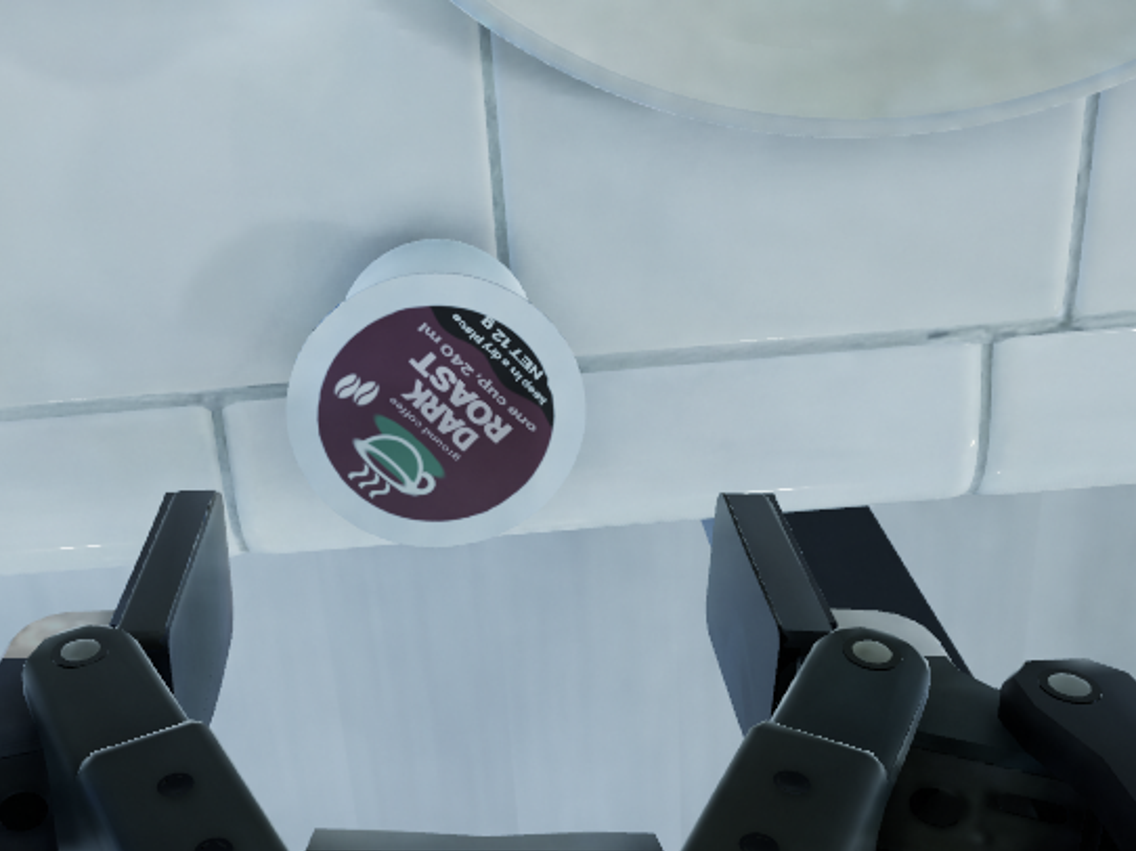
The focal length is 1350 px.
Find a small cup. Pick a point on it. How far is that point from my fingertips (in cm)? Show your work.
Where the fingertips would meet: at (472, 533), depth ~ 19.0 cm
Small cup: at (441, 409), depth ~ 22.5 cm
Forward = object depth - fingertip depth = 22.5 - 19.0 = 3.5 cm
Right of the fingertips ~ -0.5 cm
Down from the fingertips ~ -1.9 cm
Straight-line distance = sqrt(forward**2 + right**2 + down**2) = sqrt(3.5**2 + (-0.5)**2 + (-1.9)**2) = 4.0 cm
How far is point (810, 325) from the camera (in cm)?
26.9
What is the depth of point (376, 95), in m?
0.248
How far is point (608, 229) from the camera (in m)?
0.260
